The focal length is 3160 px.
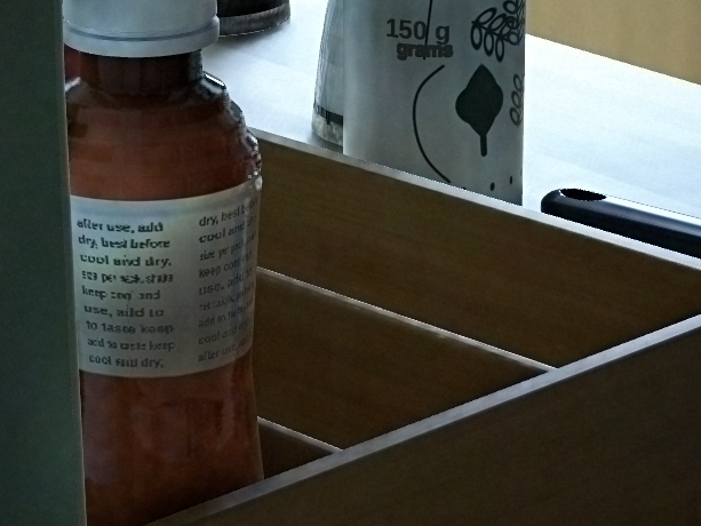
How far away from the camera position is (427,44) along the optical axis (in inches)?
32.78

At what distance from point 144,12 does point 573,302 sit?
0.659 feet

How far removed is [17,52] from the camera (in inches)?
13.44

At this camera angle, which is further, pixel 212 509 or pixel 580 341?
pixel 580 341

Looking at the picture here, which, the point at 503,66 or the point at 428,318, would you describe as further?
the point at 503,66

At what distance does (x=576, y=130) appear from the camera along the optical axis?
1.00 meters

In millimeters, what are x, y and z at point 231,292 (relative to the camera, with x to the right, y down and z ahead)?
(-22, 5, 594)

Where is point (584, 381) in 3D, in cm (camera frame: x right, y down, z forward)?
(4.8, 2.4, 65.4)

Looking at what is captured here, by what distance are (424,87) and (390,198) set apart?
63mm

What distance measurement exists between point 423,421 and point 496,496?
0.03 meters

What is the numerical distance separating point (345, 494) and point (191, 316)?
0.05 metres

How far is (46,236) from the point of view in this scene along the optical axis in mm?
350

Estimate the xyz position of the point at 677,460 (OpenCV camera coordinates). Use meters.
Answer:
(0.070, 0.043, 0.684)

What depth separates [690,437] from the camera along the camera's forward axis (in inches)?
26.97

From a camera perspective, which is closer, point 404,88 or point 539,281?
point 539,281

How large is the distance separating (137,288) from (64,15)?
5.2 cm

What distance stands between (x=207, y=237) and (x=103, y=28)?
0.04 meters

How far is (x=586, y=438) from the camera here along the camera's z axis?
0.66m

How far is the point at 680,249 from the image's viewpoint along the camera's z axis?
0.87 metres

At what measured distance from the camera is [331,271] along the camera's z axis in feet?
2.64

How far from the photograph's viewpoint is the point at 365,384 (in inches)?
27.91

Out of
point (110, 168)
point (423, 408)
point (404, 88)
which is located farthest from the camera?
point (404, 88)

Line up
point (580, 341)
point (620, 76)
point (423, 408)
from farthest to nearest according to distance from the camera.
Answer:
point (620, 76), point (580, 341), point (423, 408)
